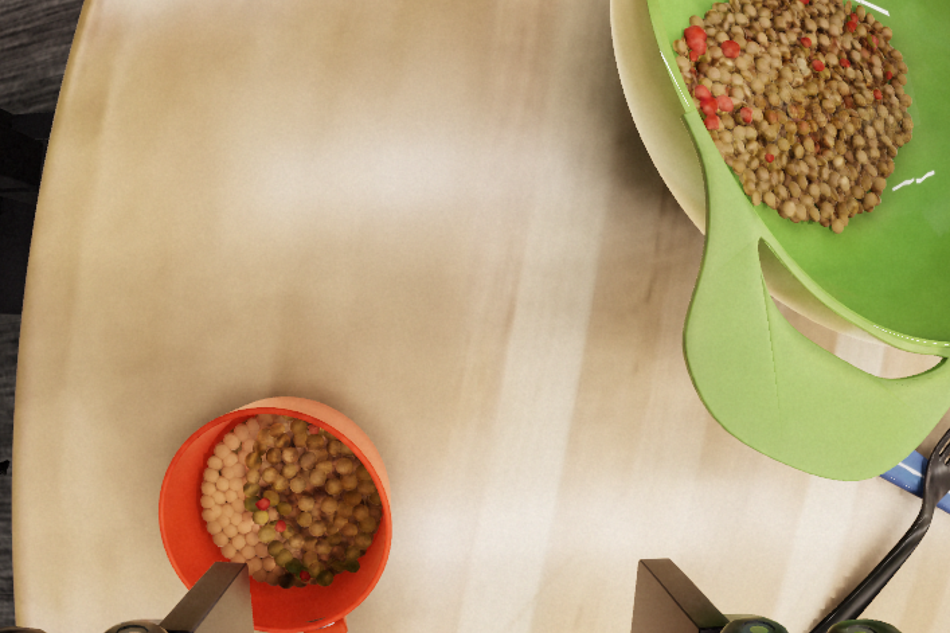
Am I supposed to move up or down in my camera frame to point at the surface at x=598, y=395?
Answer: up
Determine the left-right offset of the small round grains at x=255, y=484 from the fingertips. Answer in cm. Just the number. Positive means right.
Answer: -6.0
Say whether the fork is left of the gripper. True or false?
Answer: false
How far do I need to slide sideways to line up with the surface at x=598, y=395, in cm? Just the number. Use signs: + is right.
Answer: +5.8
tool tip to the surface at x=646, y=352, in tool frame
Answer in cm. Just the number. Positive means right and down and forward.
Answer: (+7.6, -5.1, +8.6)
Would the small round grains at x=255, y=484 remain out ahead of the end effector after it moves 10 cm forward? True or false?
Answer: false
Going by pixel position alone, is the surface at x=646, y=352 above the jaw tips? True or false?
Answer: true
